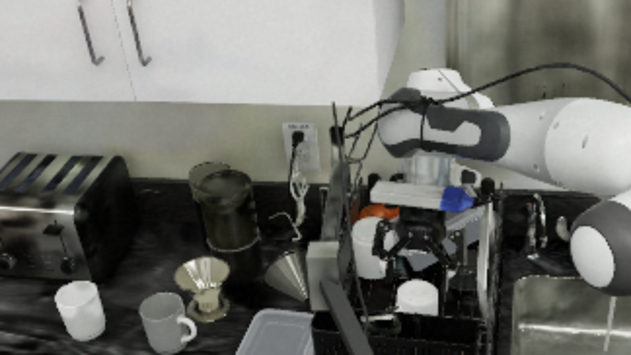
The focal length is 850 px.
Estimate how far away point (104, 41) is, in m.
1.319
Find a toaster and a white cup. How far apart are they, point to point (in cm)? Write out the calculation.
Toaster: at (18, 233), depth: about 170.8 cm
White cup: at (84, 316), depth: about 157.8 cm
Gap in the image plane: about 23.1 cm
Depth gap = 170.8 - 157.8 = 13.0 cm
Distance = sqrt(gap in the image plane^2 + depth gap^2) = sqrt(23.1^2 + 13.0^2) = 26.5 cm
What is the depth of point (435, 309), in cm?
138.1
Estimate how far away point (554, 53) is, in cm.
131.3
